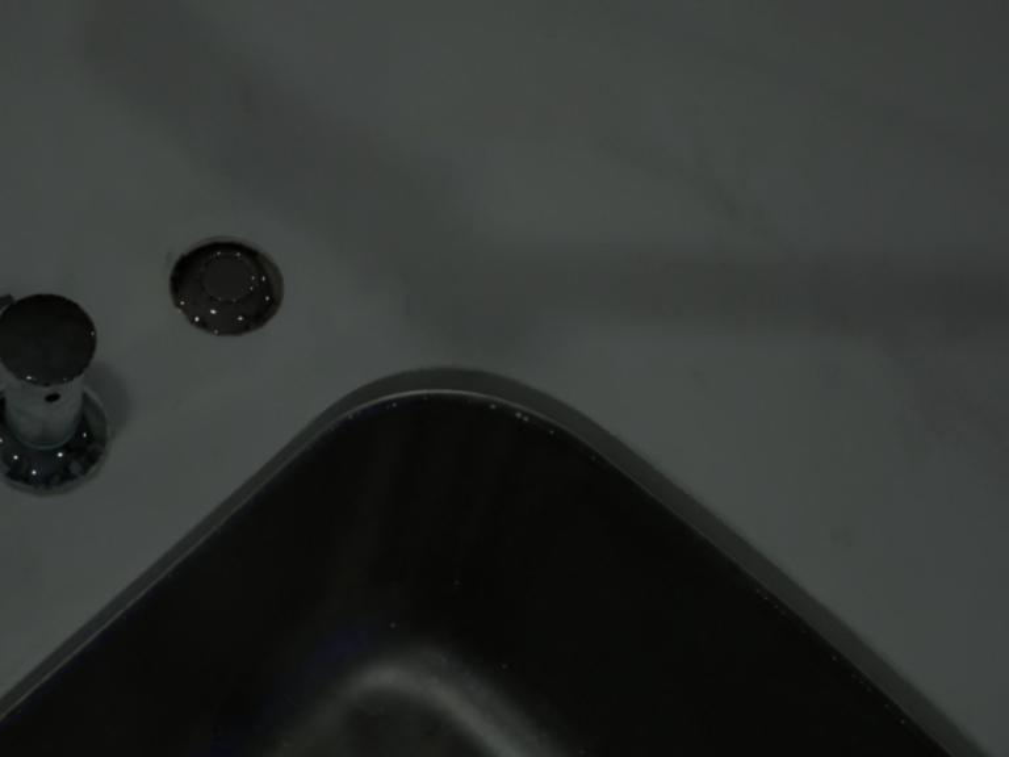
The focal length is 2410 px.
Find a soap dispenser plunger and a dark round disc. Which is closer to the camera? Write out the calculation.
Soap dispenser plunger: pixel (46, 372), depth: about 88.1 cm
Dark round disc: pixel (241, 277), depth: about 99.2 cm
Comparison: 88.1 < 99.2
Closer to the camera: soap dispenser plunger
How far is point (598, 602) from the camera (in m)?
1.081
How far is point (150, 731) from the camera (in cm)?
107.0
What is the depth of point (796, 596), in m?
0.971
